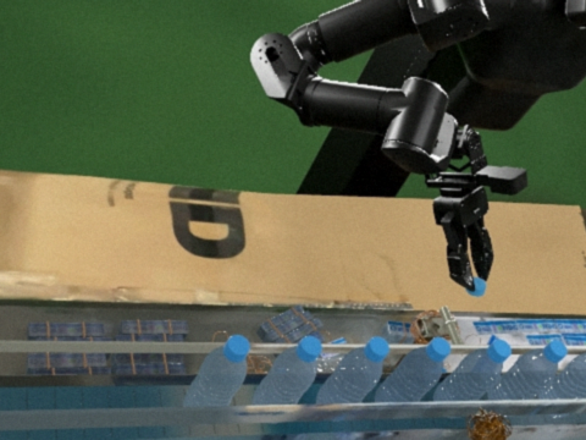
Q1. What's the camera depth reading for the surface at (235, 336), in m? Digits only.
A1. 1.23

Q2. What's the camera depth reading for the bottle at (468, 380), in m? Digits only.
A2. 1.43

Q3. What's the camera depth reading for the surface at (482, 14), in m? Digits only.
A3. 1.42

